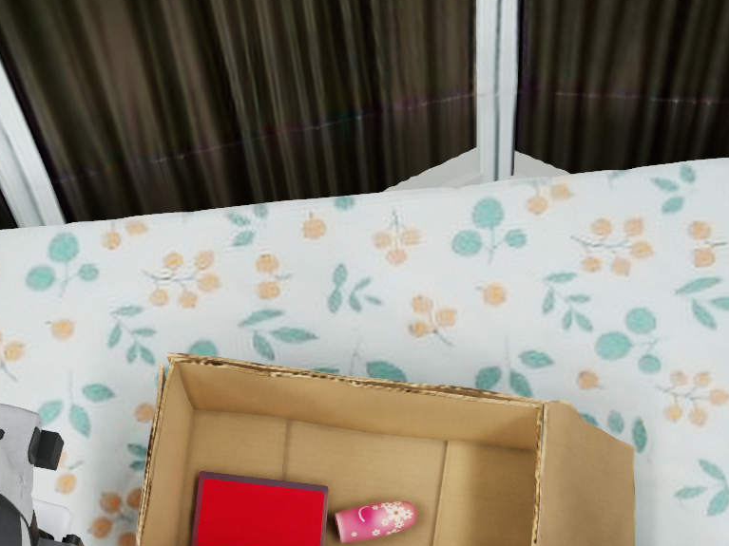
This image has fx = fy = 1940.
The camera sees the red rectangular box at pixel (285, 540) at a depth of 6.1 feet.
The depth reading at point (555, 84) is 8.1 feet.
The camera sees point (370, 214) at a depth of 6.6 feet.
